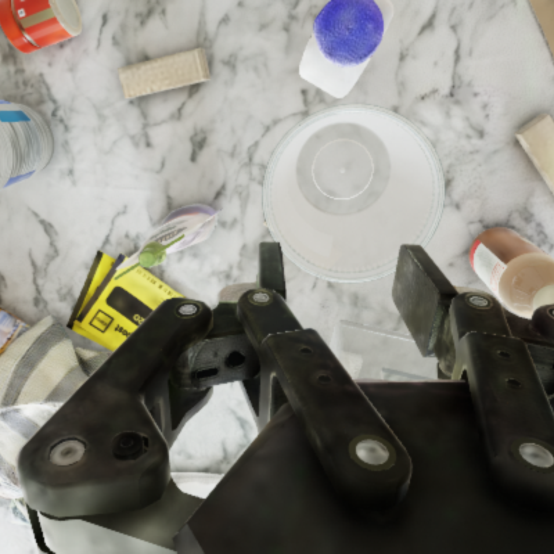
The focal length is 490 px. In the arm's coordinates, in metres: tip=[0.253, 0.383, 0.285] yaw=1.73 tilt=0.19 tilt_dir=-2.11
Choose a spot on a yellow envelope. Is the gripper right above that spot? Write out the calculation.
Yellow envelope: at (99, 263)
Going straight down, the gripper lands at: (326, 161)
Offset right in the picture: about -0.226 m
Offset up in the picture: about -0.113 m
Picture right, in the arm's axes = (cos(yaw), sin(yaw)) = (cos(1.73), sin(1.73)) = (-0.159, 0.987)
Picture up, in the arm's axes = (-sin(yaw), cos(yaw)) = (-0.987, -0.159)
Move = offset right * picture right + offset up * picture up = -0.226 * (-0.159, 0.987) + (-0.113) * (-0.987, -0.159) = (0.147, -0.205) m
Goal = tip + move = (0.253, 0.383) + (0.147, -0.205) = (0.400, 0.178) m
Length of the move = sqrt(0.147^2 + (-0.205)^2) = 0.252 m
Lined up (within 0.02 m)? 0.252 >= 0.02, so no
